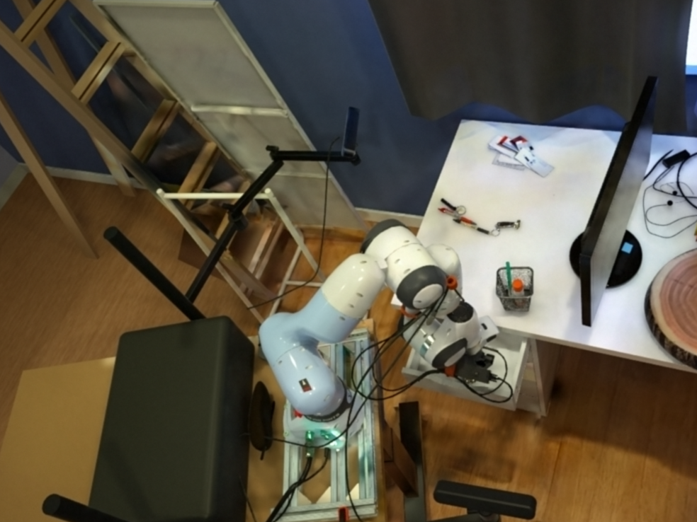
What distance is the spot at (115,344) from the camera at?
A: 4.9 meters B: 7.5 meters C: 3.2 meters
C
Quick one: depth of the black mesh pen holder at (511,305)?
A: 1.8 meters B: 0.6 meters C: 0.3 meters D: 1.0 meters
A
In this image, which is closer: the black monitor at (591,253) or the long card at (540,170)?
A: the long card B: the black monitor
B
Tell me the distance from the camera to the spot at (144,448).
A: 3.6 meters B: 1.7 meters
B
How far is it from the black mesh pen holder at (511,305) over to the spot at (159,274)?
A: 0.9 meters B: 2.9 meters C: 0.5 meters D: 1.7 meters
A
What's the camera depth reading for the spot at (202,23)?
A: 1.1 meters B: 2.0 meters
B
